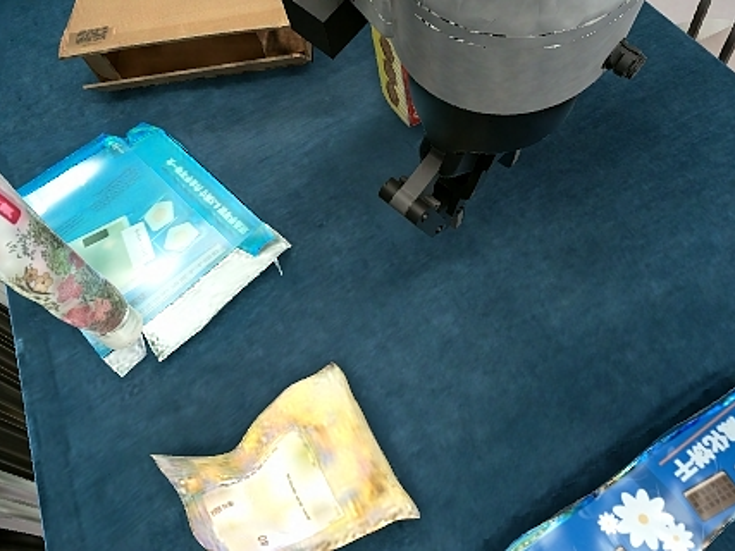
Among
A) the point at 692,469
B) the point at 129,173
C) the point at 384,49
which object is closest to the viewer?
the point at 692,469

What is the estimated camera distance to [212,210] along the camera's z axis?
0.494 meters

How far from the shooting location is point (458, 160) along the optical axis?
0.282 m

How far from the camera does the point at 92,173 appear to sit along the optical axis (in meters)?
0.531

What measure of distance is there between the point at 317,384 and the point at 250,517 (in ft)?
0.303

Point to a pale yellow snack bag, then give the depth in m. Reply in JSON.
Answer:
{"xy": [308, 443], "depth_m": 0.367}

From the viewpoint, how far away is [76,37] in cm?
51.4

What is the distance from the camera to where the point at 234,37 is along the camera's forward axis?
0.592 metres

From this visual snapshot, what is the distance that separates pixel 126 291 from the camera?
1.535ft

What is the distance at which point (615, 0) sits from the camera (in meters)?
0.171

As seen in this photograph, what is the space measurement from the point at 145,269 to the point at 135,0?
24.2 centimetres

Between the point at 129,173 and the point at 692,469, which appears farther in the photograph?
the point at 129,173

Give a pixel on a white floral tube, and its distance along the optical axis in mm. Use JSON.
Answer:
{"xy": [73, 291], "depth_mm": 378}

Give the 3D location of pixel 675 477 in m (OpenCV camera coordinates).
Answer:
(0.156, 0.103, 0.317)

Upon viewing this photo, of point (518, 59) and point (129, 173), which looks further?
point (129, 173)

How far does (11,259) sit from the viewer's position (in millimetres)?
336

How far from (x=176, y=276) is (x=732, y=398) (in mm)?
375

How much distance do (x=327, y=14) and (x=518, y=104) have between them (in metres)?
0.085

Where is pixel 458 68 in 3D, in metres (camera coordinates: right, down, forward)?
(0.029, -0.067, 0.199)
